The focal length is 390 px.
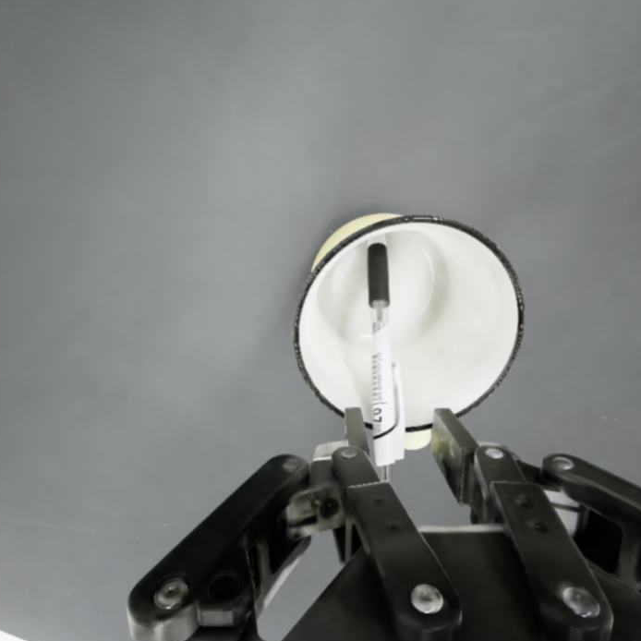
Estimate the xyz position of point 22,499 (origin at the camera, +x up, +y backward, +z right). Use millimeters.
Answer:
(-138, -300, -229)

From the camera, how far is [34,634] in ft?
1.162

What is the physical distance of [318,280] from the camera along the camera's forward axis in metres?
0.155

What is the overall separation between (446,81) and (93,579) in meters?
0.451

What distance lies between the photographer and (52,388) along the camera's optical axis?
0.874 ft

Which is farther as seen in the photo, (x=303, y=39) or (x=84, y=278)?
(x=84, y=278)

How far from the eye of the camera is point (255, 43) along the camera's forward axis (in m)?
0.198

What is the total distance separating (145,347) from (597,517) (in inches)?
9.73

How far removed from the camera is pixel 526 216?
226 mm

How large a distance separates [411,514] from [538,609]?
26.2 centimetres

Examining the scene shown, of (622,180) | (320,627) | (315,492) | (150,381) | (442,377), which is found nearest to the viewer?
(320,627)

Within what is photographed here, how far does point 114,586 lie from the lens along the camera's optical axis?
33.2 cm

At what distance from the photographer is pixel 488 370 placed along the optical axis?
171 millimetres

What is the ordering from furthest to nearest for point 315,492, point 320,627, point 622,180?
point 622,180, point 315,492, point 320,627

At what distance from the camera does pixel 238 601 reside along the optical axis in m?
0.072

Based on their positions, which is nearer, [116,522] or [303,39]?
[303,39]

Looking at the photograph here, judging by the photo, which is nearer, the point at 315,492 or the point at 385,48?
the point at 315,492

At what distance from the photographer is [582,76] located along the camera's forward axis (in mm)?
202

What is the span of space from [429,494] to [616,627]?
248 millimetres

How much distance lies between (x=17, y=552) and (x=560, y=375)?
17.52 inches

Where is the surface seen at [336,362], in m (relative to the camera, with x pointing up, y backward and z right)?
(-0.022, -0.202, 0.009)

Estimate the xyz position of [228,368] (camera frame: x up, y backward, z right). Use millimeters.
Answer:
(-32, -261, -62)

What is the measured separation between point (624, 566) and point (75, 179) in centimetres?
28.6
